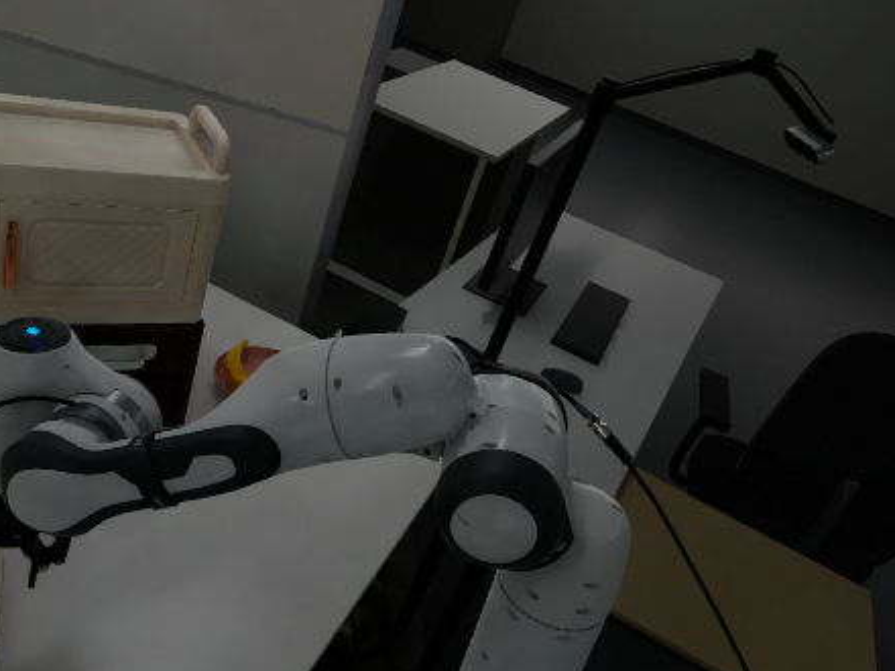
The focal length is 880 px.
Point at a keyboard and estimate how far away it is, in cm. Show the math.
Pixel: (594, 330)
Edges: (569, 311), (614, 333)
Size in the image = √((614 - 569)² + (333 - 311)²) = 50 px
Real size ≈ 12.8 cm
Distance from the camera = focal length × real size / size in the image = 880 × 12.8 / 50 = 225.3 cm
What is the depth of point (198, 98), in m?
1.973
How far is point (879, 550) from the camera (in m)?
2.080
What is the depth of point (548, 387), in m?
0.816
